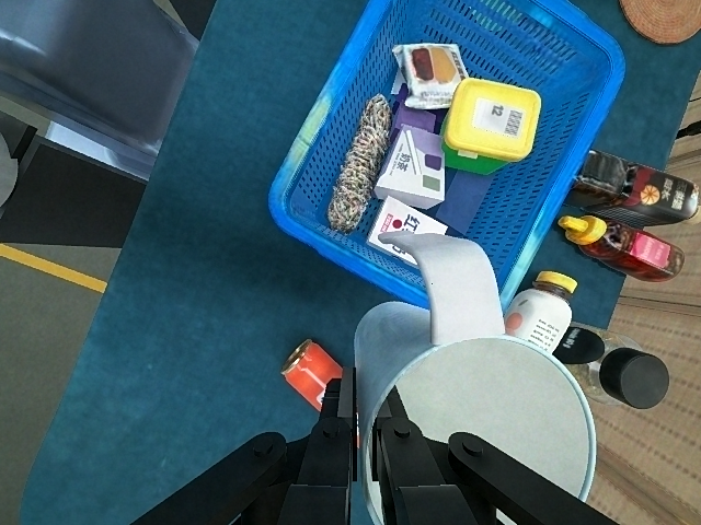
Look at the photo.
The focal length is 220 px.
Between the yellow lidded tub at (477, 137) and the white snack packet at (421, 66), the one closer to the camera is the yellow lidded tub.
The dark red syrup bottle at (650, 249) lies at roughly 292 mm from the camera.
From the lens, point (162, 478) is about 291 mm away.
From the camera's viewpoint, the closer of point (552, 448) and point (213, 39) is point (552, 448).
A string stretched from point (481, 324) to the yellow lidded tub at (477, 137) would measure 226 mm.
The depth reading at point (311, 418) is 306 mm.
